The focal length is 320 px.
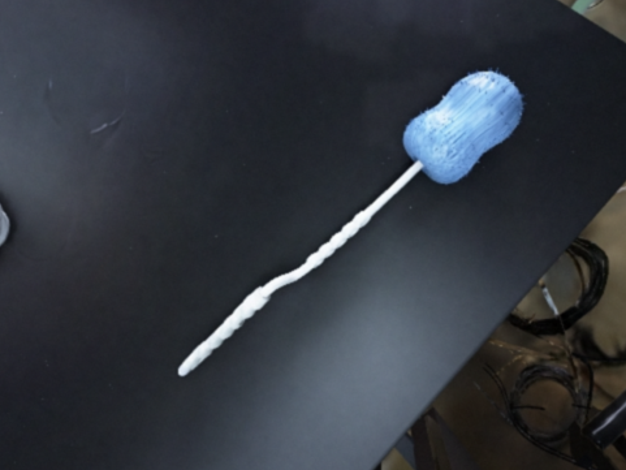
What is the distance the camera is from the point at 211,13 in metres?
0.305

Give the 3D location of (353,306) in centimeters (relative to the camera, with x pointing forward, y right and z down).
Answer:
(27.5, 3.5, 5.9)

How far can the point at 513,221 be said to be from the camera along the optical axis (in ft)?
0.809

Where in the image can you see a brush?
(440, 139)

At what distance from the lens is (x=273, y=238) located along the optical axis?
291 millimetres

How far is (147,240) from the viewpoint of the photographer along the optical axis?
0.318 meters

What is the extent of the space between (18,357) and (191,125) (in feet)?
0.925

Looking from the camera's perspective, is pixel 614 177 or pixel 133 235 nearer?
pixel 614 177

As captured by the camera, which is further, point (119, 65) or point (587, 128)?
point (119, 65)

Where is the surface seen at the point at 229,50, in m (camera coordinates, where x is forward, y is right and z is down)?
(0.300, -0.077, -0.175)

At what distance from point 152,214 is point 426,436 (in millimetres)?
896

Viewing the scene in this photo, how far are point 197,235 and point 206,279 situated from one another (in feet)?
0.135

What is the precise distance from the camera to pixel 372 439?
0.892 feet

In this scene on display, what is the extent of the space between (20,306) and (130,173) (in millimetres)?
172

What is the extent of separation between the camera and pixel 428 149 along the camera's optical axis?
0.214 metres

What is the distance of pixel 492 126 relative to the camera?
20.6 centimetres

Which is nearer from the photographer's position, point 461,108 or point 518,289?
point 461,108

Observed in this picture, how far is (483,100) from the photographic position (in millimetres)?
202
